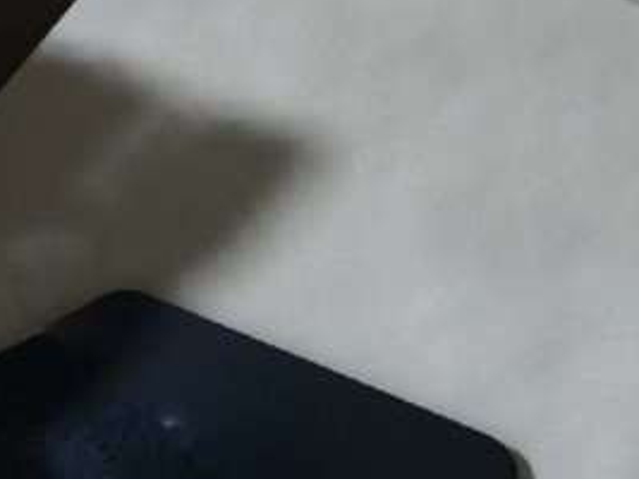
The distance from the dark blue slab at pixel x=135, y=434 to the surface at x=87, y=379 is 0.04 m.
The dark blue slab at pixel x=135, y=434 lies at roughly 1.30 m from the camera.
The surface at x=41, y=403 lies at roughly 1.31 m from the camera.
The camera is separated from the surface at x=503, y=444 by 1.30 m.
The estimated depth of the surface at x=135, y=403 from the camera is 1.31 m.
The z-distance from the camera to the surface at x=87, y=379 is 1.32 m.
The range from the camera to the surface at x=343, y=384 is 1.32 m.
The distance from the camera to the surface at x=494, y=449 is 1.30 m.
